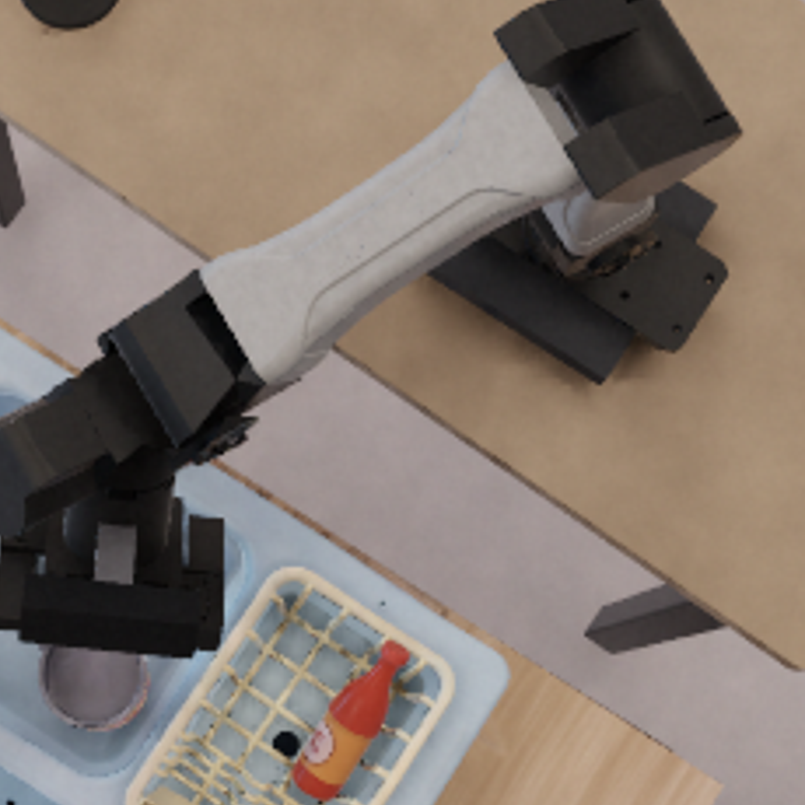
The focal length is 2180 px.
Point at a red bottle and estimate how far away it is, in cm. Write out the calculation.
Location: (337, 743)
Edge pixels: (310, 794), (396, 644)
Size in the image = sqrt((396 - 310)**2 + (794 - 644)**2) = 173 px
True size ~ 10.8 cm
Depth = focal length * true size / size in the image = 2180 * 10.8 / 173 = 136.1 cm
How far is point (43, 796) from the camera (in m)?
1.33
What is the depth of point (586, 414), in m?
1.44
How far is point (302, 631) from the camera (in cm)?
136.1
